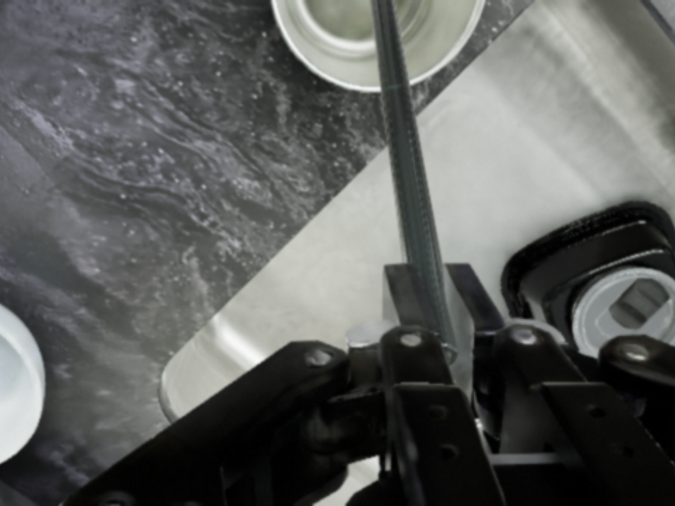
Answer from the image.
distance between the long dark grey rod @ <383, 14> and the point at <34, 124>: 0.23 meters
camera range to the point at <352, 221>: 0.57 meters
camera distance difference the point at <480, 158> vs the long dark grey rod @ <383, 14>: 0.30 meters
closer to camera (the point at <34, 124> vs the point at <554, 191>): the point at <34, 124>
depth at the point at <270, 406>: 0.11 meters
